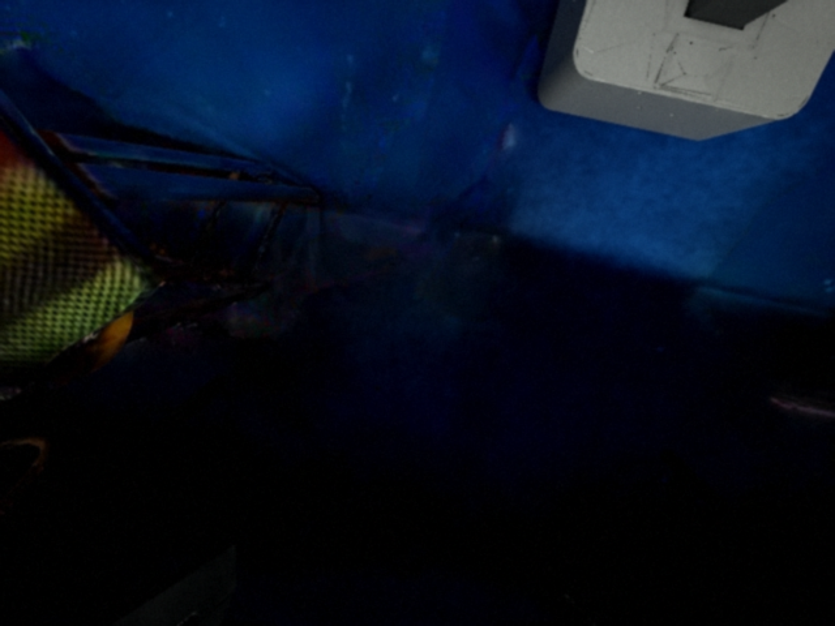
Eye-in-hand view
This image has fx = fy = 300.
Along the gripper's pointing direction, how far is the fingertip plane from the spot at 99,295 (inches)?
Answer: 8 inches from the fingertips.
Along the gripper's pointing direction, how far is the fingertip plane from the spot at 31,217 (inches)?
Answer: 7 inches from the fingertips.
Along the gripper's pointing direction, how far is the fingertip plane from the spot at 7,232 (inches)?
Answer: 7 inches from the fingertips.
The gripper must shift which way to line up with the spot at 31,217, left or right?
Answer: left
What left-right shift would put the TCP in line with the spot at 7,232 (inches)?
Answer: Should be 15 inches to the left.
